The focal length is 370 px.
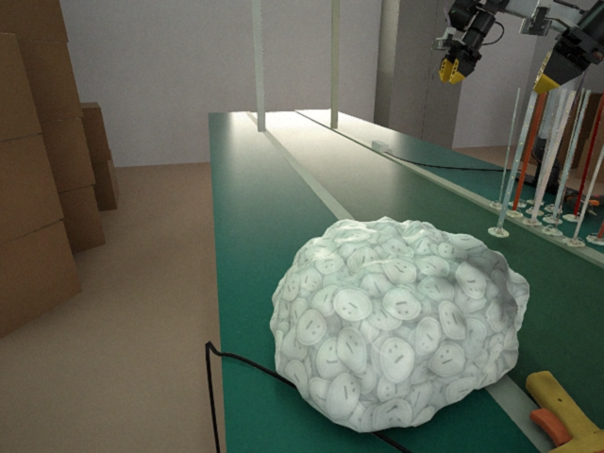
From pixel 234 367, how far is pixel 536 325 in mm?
446

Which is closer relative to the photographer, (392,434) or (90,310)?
(392,434)

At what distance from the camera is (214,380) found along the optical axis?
139.0cm

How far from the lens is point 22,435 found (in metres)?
1.19

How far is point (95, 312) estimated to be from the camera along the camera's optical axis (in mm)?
1775

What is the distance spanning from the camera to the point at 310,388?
0.38 metres

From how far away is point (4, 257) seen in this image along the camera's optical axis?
5.140 feet

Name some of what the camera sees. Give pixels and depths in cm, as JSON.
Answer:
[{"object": "yellow glue gun", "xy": [567, 438], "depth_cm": 35.8}]

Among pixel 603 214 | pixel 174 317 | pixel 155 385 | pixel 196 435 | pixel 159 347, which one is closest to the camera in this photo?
pixel 603 214

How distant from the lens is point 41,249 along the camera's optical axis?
5.596 feet

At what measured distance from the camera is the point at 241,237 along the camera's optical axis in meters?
0.83

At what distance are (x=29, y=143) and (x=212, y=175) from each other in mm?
934

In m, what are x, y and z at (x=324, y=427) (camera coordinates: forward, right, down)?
(0.391, 0.023, 0.211)

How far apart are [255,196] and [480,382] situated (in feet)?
2.58

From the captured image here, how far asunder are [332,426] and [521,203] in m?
0.87

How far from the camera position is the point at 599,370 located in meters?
0.48

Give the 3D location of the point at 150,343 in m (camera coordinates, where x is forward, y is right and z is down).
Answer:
(1.575, -0.639, 0.495)

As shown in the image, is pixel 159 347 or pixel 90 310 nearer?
pixel 159 347
